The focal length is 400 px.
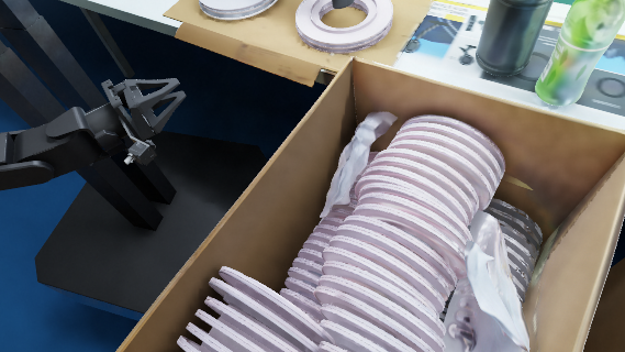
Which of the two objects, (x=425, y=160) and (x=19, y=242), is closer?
(x=425, y=160)

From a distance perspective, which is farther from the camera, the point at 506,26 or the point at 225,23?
the point at 225,23

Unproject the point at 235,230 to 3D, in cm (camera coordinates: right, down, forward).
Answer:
(-11.4, 8.1, 59.8)

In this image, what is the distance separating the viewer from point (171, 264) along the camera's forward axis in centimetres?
116.5

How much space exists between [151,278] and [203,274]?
26.45 inches

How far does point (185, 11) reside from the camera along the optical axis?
923 millimetres

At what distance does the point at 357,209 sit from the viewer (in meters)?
0.635

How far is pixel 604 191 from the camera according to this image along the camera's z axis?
1.833ft

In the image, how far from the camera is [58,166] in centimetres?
60.1

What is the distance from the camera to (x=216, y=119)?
1.814 metres

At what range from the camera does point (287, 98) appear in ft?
6.019

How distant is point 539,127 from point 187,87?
5.583ft

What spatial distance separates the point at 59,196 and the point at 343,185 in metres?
1.433

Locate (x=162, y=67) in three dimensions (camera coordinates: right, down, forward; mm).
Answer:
(-780, -560, 2066)

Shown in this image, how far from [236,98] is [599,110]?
1.500 metres

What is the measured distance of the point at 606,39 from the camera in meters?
0.535

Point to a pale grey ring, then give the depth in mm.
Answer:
(219, 2), 872 mm

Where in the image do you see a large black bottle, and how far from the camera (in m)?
[508,21], 0.613 m

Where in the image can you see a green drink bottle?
(579, 30)

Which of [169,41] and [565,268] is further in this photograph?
[169,41]
